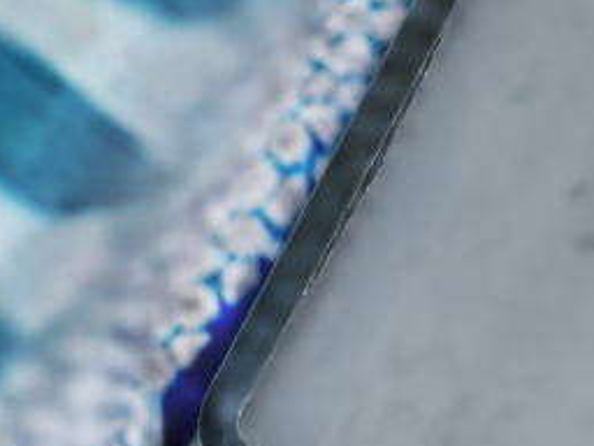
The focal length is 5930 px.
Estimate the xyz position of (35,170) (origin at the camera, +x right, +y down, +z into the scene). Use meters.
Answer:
(-0.027, -0.005, 0.612)

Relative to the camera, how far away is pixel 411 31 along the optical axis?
572 mm

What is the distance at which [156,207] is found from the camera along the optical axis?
60.8cm

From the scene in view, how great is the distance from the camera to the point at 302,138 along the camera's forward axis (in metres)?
0.611

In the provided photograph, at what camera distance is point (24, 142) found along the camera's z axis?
61.2 centimetres

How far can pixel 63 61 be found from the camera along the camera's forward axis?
61.5 cm

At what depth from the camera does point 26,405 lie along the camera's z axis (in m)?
0.599

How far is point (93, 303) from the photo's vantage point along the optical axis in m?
0.604

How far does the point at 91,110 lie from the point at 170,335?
0.027m

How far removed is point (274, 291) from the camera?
564mm

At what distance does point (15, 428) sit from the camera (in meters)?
0.598

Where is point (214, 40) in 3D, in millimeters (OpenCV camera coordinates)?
(-9, -19, 616)

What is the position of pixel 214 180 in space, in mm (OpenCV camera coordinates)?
(-8, -4, 609)
